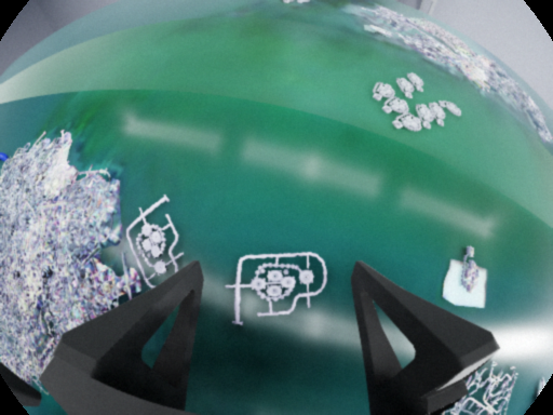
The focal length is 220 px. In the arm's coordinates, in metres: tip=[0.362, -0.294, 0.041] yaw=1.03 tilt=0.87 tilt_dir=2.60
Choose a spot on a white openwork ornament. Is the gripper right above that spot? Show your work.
White openwork ornament: pixel (426, 110)
Spot straight below the gripper: (277, 273)
Gap right in the picture ≈ 0.150 m
Gap up in the picture ≈ 0.145 m
Picture right, in the arm's axes = (cos(yaw), sin(yaw)) = (cos(1.03), sin(1.03)) = (0.515, 0.857)
Picture up, in the arm's axes = (-sin(yaw), cos(yaw)) = (-0.857, 0.515)
Move = gap right · picture right + gap up · picture up = 0.150 · (0.515, 0.857) + 0.145 · (-0.857, 0.515) = (-0.047, 0.203) m
New position = tip + move = (0.362, -0.294) + (-0.047, 0.203) = (0.315, -0.091) m
Distance to move = √((-0.047)² + 0.203²) = 0.208 m
Lined up (within 0.02 m)? 0.208 ≥ 0.02, so no
